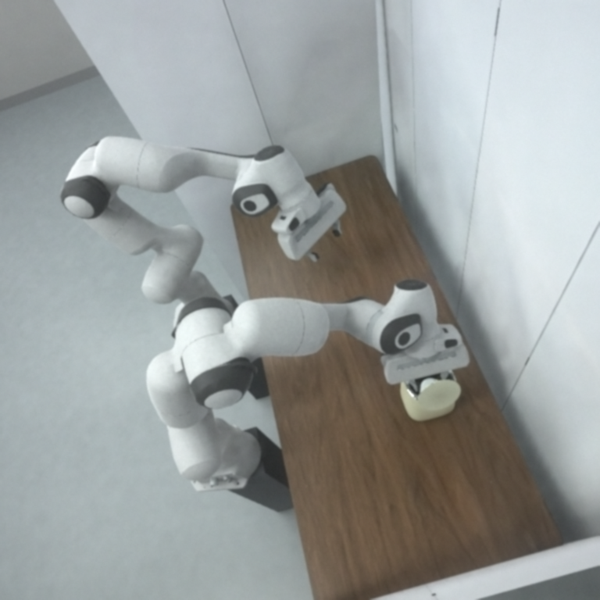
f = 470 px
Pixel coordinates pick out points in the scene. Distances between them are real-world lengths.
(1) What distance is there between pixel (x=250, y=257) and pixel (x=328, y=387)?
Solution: 1.9 feet
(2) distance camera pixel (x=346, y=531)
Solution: 3.8 feet
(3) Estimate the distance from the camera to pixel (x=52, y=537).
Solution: 6.9 feet
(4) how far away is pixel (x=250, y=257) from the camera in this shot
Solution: 5.5 feet
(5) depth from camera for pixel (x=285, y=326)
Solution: 2.7 feet
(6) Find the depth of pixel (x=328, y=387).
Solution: 4.5 feet
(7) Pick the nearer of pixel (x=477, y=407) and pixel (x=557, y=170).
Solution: Pixel (x=557, y=170)
